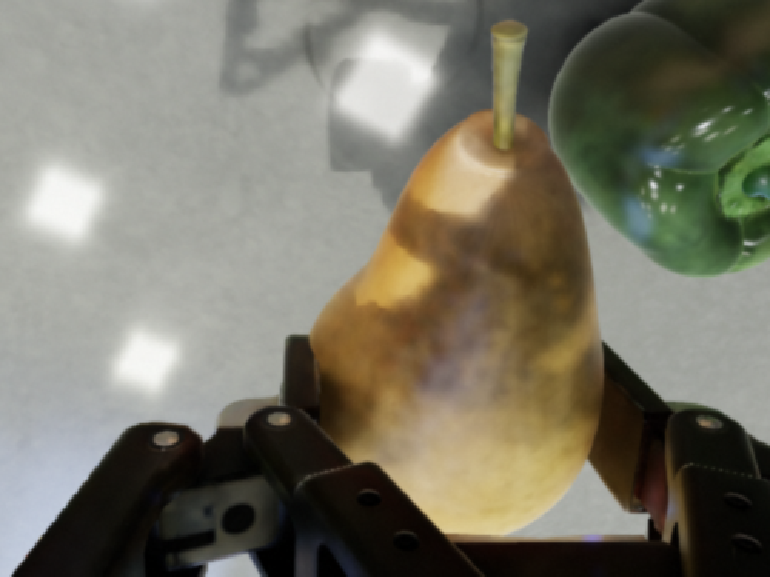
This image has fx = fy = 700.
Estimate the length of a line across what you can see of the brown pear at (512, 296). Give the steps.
Actual size ≈ 4.5 cm
Endpoints: (388, 221), (601, 350)
Apparent size = √((601 − 388)² + (350 − 221)²) = 249 px
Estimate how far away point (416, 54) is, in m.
0.24
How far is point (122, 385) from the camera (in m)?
0.34
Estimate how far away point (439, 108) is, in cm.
25.8
